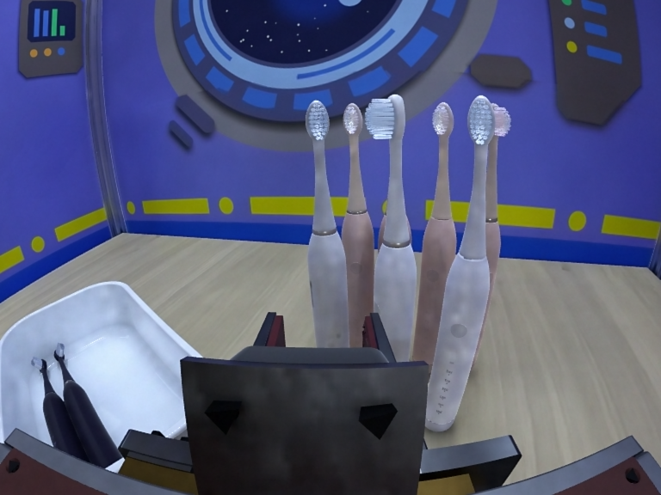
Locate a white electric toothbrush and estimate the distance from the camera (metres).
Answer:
[330, 319], 0.199 metres

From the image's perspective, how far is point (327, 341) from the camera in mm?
207

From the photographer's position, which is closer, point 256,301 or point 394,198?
point 394,198

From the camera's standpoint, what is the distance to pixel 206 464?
30 millimetres

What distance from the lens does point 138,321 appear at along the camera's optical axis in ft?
0.871

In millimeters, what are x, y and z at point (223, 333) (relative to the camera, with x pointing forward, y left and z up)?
(314, 113, -90)

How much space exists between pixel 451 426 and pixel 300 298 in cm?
22.7

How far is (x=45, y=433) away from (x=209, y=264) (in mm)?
347

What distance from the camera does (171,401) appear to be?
215 millimetres

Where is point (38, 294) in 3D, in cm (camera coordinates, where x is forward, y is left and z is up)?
(39.1, 51.6, -8.3)

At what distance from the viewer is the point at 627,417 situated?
15.0 cm

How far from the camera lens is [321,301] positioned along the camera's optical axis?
0.640 feet

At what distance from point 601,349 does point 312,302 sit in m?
0.292

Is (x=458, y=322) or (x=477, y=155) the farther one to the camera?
(x=458, y=322)

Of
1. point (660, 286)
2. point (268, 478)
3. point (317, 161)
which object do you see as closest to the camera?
point (268, 478)

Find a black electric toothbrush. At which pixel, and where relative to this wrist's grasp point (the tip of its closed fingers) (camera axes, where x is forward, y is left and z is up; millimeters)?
[108,453], offset (10, 140, -96)

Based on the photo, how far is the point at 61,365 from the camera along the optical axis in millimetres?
219

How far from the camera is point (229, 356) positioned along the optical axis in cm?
28.1

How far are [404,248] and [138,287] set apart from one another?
412mm
